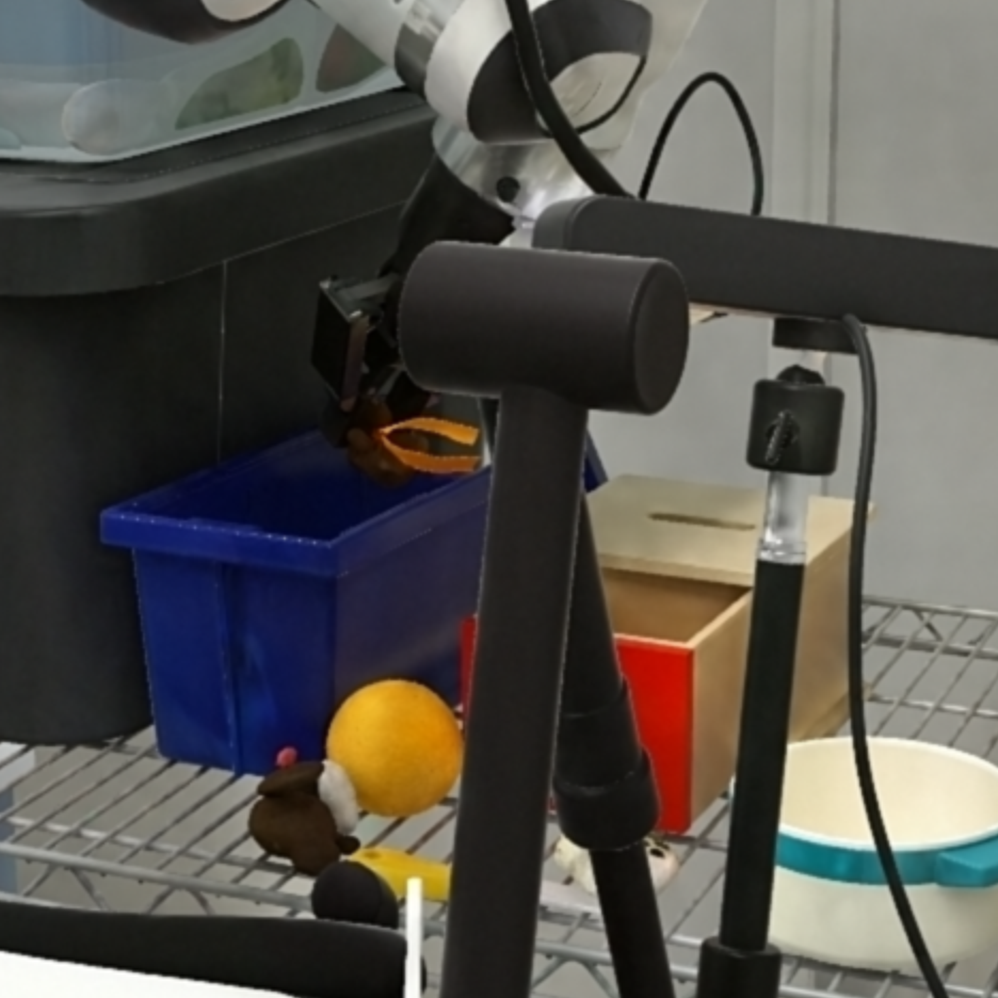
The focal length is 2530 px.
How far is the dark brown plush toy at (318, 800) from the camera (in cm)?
124.2
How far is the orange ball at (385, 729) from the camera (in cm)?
121.0
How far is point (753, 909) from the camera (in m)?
0.75
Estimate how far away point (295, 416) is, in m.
1.43
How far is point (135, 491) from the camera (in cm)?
128.3
